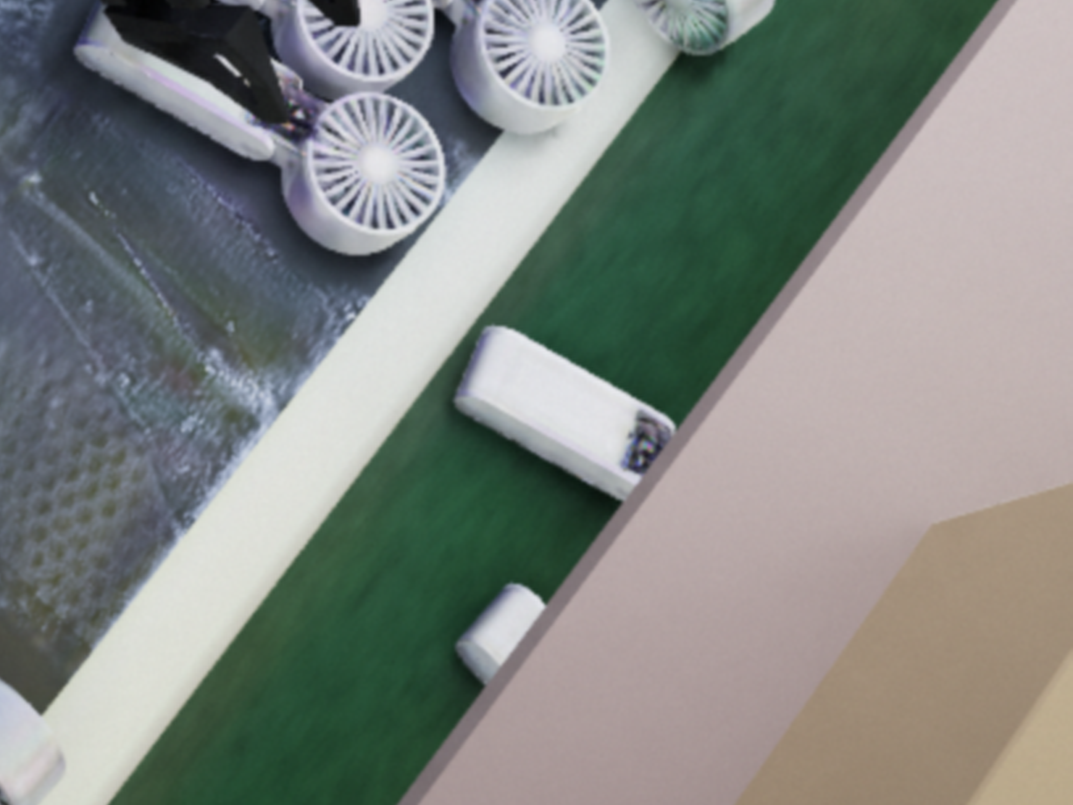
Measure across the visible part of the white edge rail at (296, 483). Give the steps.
Actual span ≈ 4.5 cm
Edges: (252, 450), (330, 509)
Span in the image = √((330 - 252)² + (509 - 450)²) = 98 px
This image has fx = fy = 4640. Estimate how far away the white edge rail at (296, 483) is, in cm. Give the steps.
Distance = focal length · actual span / span in the image = 4640 · 4.5 / 98 = 213.1 cm
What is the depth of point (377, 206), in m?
2.053
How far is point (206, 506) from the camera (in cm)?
202.3
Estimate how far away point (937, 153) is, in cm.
164.7
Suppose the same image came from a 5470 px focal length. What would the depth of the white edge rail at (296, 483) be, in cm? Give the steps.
Distance = focal length · actual span / span in the image = 5470 · 4.5 / 98 = 251.2 cm
